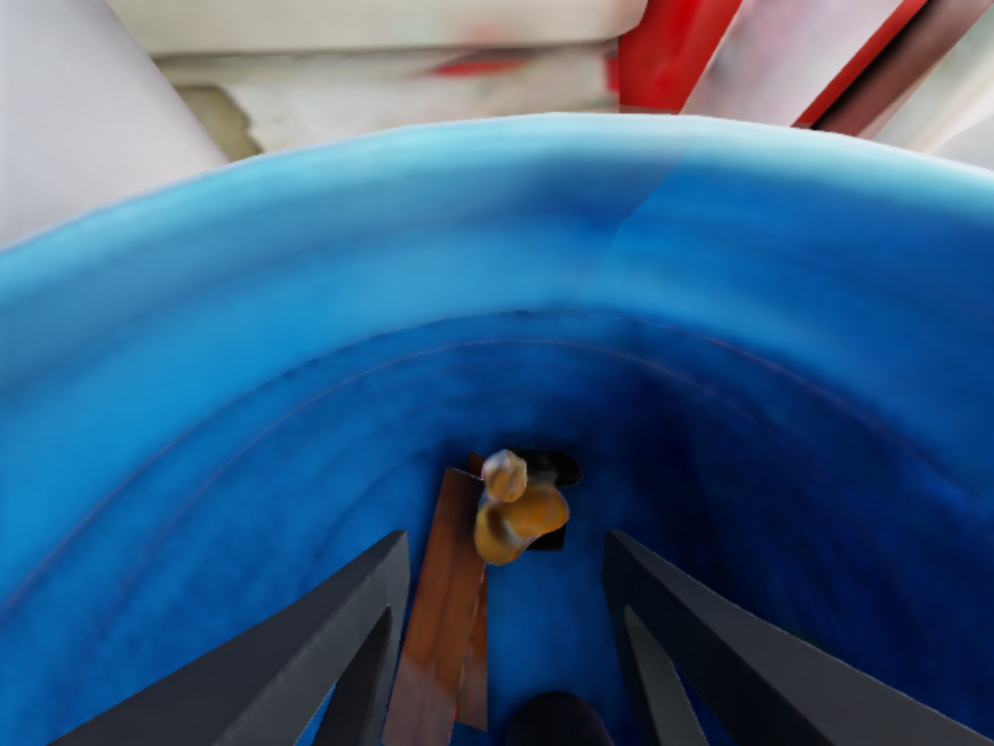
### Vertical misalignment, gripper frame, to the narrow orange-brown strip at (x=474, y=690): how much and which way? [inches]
down by 3.0

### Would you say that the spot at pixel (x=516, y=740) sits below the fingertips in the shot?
yes

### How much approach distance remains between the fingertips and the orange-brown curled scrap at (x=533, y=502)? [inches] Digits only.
1.4

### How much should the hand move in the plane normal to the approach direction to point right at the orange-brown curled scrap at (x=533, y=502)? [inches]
right by 0.4 / down by 0.5

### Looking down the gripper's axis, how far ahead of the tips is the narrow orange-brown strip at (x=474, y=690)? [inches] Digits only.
0.9

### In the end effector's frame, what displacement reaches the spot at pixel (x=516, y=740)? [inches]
right by 0.2 / down by 3.2 / forward by 0.5

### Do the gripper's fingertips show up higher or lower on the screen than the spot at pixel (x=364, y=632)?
higher

